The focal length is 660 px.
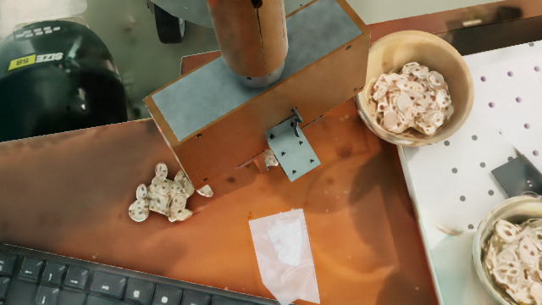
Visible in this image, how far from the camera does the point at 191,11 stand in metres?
1.187

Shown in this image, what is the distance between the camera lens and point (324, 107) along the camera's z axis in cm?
50.6

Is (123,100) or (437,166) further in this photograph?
(123,100)

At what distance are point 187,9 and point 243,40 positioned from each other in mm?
844

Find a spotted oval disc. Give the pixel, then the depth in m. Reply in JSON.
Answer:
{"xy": [174, 210], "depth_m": 0.577}

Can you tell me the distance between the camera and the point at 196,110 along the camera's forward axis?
1.419ft

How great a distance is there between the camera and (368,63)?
57.5 centimetres

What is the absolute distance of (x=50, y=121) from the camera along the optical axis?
100.3 centimetres

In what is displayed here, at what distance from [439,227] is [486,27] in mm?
222

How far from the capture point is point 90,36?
1.090 m

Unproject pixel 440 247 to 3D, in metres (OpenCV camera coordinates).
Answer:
(0.144, 0.081, 0.560)

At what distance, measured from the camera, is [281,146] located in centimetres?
49.6

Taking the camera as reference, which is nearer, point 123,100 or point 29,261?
point 29,261

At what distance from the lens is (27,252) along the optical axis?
0.559 metres

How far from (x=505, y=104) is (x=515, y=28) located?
121 mm

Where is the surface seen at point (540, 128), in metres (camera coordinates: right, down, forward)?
(0.241, -0.022, 0.588)

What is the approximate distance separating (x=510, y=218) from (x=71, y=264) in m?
0.371

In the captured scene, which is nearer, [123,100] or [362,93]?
[362,93]
